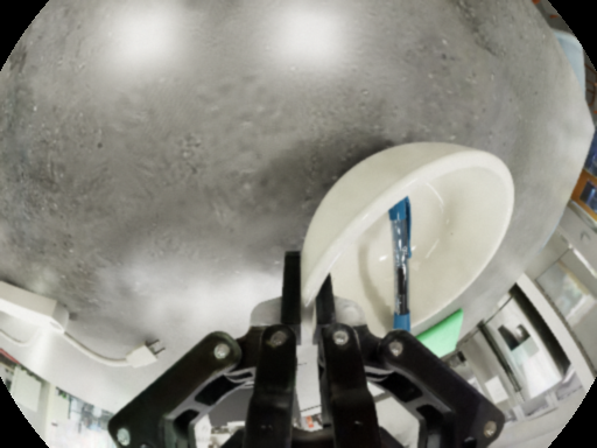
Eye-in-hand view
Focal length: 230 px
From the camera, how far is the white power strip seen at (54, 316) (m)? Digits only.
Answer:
0.132
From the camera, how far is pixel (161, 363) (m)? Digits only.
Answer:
0.261
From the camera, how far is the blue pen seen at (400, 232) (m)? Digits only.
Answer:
0.121
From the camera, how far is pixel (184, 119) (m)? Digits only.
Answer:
0.101
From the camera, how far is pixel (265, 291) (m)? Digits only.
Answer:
0.197
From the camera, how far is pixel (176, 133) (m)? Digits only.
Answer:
0.104
